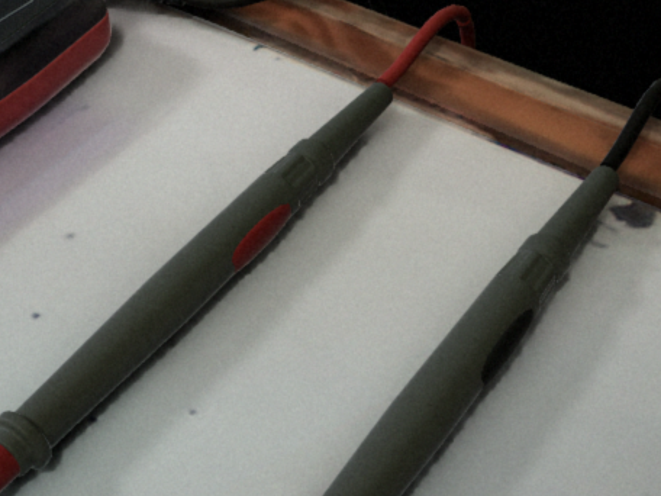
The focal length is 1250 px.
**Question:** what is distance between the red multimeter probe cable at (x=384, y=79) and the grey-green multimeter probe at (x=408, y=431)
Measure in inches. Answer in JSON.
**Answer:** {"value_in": 3.6}

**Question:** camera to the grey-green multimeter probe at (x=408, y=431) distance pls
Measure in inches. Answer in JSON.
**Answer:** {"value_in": 7.5}

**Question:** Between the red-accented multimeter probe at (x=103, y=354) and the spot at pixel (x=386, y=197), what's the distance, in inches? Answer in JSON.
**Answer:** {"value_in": 2.6}

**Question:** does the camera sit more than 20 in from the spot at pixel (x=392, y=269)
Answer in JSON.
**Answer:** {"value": false}

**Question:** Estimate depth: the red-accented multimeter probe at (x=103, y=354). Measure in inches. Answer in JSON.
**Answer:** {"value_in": 8.0}

